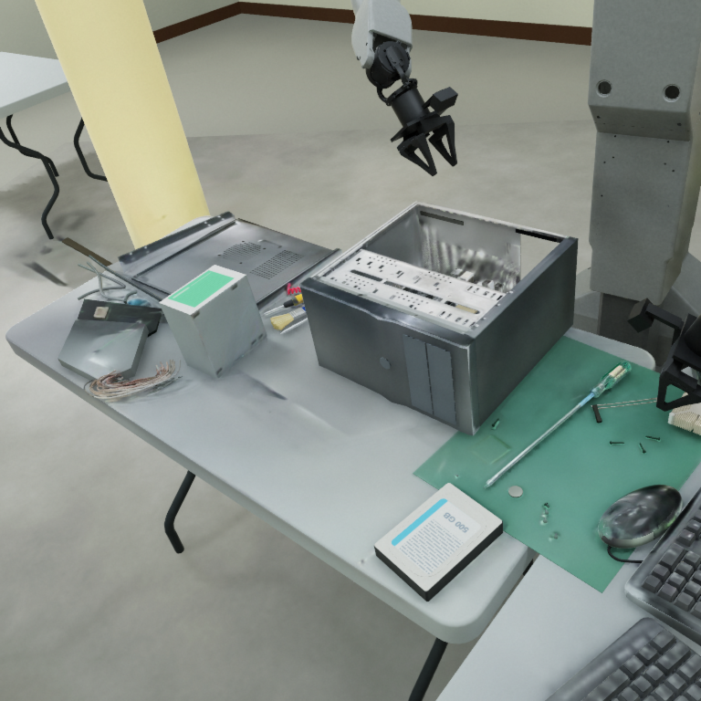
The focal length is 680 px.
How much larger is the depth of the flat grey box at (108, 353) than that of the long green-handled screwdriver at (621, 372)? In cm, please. 26.1 cm
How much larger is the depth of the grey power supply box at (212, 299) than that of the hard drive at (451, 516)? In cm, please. 29.2 cm
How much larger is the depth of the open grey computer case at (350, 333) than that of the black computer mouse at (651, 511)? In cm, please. 25.2 cm
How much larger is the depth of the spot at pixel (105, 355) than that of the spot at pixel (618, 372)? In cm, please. 25.8 cm
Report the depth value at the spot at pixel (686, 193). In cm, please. 137.7 cm
